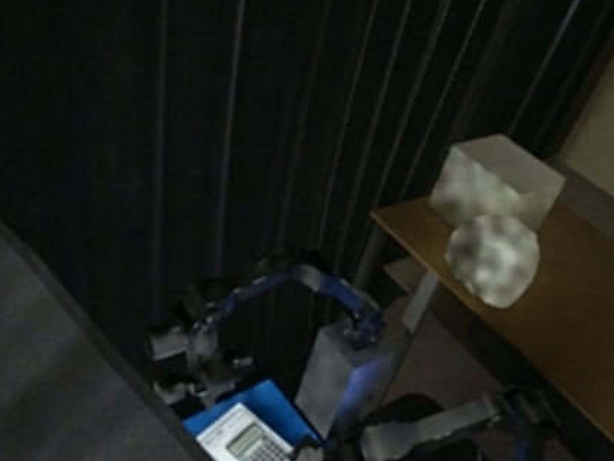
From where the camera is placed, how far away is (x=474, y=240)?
1.693m

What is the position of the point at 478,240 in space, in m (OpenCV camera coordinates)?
(0.466, 0.030, 1.676)

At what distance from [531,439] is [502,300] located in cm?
76.3

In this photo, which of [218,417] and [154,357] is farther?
[218,417]

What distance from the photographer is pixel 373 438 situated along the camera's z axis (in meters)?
0.939

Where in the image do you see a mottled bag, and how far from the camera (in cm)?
[505,256], 162.1 cm

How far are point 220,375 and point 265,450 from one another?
7.59 inches

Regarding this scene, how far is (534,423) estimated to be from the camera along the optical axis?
0.942 metres

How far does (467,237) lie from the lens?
5.621ft

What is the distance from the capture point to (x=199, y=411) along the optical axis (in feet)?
4.098

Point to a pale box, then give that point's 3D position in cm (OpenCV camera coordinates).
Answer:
(505, 177), at (57.4, -15.0, 180.1)

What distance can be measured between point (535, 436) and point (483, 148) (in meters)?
1.146

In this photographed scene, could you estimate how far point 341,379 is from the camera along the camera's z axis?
1487 millimetres

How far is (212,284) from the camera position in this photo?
1.086m

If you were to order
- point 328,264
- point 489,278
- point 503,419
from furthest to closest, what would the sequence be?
point 489,278
point 328,264
point 503,419

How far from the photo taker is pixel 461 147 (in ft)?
6.207

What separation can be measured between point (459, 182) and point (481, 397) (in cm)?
105.8

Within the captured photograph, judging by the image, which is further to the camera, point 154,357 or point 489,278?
point 489,278

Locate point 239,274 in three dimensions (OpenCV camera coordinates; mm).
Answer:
(-124, 81, 1111)
